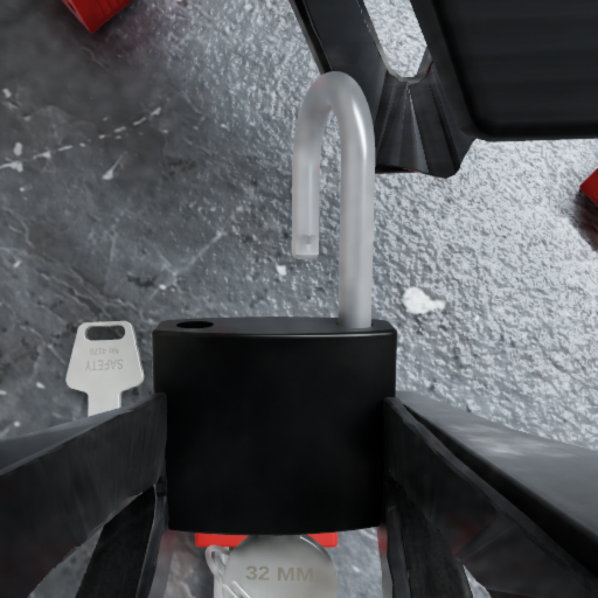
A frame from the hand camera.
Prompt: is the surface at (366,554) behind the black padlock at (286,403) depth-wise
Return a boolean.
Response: True

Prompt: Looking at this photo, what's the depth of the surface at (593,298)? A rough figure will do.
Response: From where the picture was taken, the surface at (593,298) is about 21 centimetres away.

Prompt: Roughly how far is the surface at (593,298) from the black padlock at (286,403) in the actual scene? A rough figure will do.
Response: Straight-line distance, the surface at (593,298) to the black padlock at (286,403): 16 centimetres.

